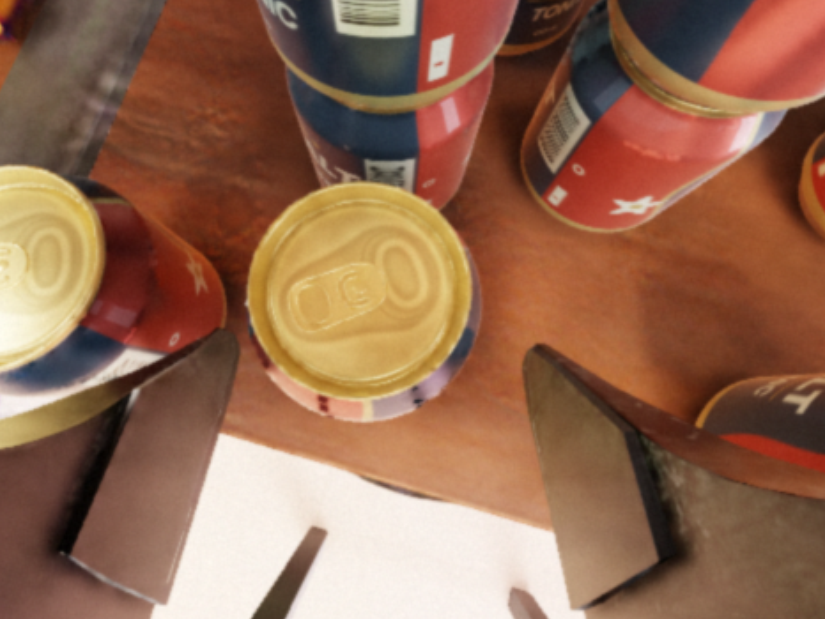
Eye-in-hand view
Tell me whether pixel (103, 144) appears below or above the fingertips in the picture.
Above
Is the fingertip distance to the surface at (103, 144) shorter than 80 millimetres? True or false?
False
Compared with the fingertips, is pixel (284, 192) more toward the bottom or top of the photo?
Top
